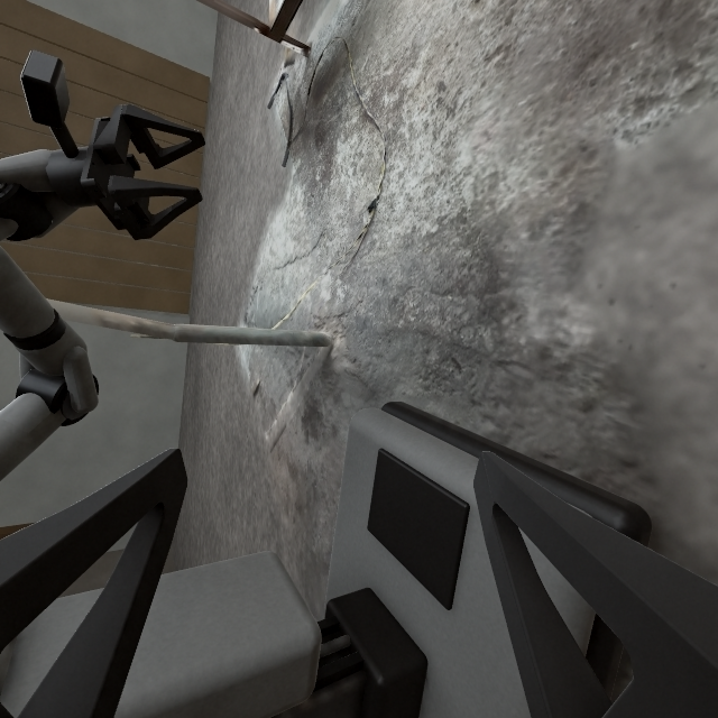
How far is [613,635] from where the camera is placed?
435mm

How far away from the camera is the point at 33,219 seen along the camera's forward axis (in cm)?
40.0

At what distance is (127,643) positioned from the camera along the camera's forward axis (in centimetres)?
8.6

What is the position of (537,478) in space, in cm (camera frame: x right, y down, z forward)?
(23.8, 15.9, 51.0)

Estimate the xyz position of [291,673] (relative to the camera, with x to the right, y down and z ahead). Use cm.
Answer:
(-7.1, 33.0, 40.3)

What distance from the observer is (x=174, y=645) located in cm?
37.8

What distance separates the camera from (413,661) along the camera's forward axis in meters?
0.528

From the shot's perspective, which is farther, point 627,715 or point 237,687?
point 237,687

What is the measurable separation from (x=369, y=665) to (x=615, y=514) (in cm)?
37.2

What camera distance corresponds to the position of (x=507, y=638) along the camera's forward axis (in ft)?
1.427

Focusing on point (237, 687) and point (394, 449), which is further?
point (394, 449)

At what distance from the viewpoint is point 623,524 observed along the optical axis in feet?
1.389

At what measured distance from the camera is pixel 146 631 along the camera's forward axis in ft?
1.279

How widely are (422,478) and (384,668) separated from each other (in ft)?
0.819

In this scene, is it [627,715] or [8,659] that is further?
[8,659]

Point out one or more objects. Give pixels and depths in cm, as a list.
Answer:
- long grey pole [169, 331]: 97.3 cm
- electric cord [373, 204]: 103.7 cm

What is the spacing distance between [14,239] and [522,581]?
543mm

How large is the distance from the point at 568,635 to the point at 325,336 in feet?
3.693
